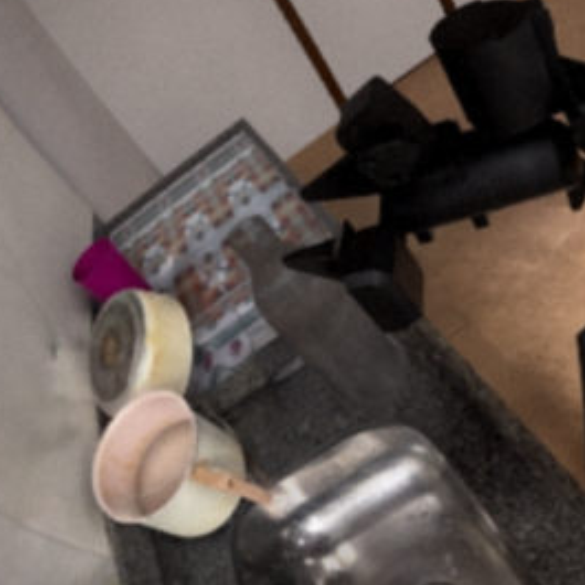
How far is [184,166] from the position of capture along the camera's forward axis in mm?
1171

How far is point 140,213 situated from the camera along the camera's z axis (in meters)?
1.18

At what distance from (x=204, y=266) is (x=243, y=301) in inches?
6.12

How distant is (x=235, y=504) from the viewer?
1.804 ft

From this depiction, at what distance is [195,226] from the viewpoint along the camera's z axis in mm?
993

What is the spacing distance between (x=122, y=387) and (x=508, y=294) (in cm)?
123.8

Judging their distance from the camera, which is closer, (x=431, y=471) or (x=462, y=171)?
(x=462, y=171)

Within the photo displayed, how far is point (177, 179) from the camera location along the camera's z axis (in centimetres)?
118.5

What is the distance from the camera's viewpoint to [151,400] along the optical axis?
59.1 cm

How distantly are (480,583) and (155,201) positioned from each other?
1047mm

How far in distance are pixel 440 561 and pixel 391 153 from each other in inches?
21.53

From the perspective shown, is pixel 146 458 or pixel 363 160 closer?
pixel 363 160

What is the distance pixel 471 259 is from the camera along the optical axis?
1608mm

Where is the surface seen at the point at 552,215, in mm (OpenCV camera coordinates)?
(902, -239, 1513)

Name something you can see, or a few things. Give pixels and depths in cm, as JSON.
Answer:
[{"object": "magenta beaker", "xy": [107, 261], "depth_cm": 82.3}, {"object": "cream pot", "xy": [162, 466], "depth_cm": 59.5}]

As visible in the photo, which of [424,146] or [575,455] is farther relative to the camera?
[575,455]

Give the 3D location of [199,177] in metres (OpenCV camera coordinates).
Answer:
(-0.222, -0.267, 1.120)

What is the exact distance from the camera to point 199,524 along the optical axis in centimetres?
52.5
